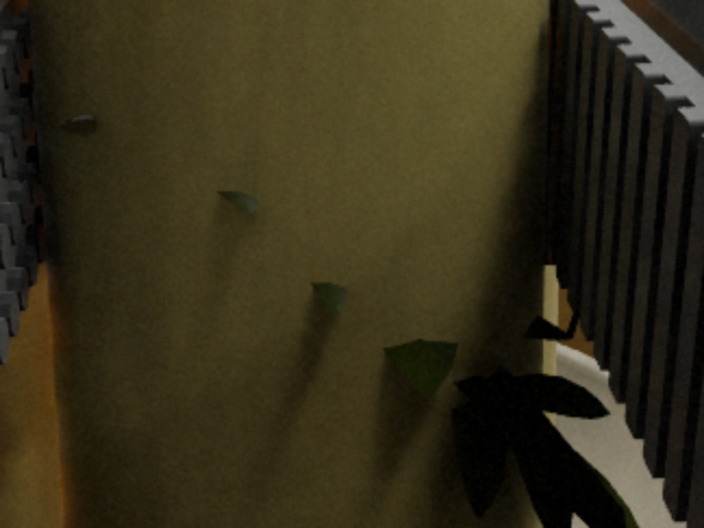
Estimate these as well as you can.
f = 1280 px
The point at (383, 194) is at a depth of 3.4in.
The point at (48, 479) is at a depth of 6.9in.
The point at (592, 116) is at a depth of 3.5in.
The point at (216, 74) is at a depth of 3.3in.
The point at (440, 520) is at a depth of 3.7in.
